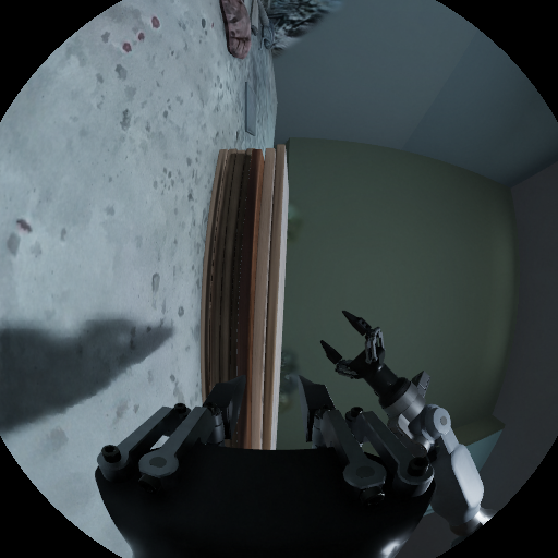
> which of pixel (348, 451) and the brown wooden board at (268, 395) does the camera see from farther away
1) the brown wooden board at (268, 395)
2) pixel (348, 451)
1
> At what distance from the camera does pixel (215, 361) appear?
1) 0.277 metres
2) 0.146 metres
1
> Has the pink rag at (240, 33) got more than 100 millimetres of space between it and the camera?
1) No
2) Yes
2
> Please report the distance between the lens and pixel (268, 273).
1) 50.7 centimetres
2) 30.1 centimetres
2
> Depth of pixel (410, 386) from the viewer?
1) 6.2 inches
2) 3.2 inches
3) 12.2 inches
3
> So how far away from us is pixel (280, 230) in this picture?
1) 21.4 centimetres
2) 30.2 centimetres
2
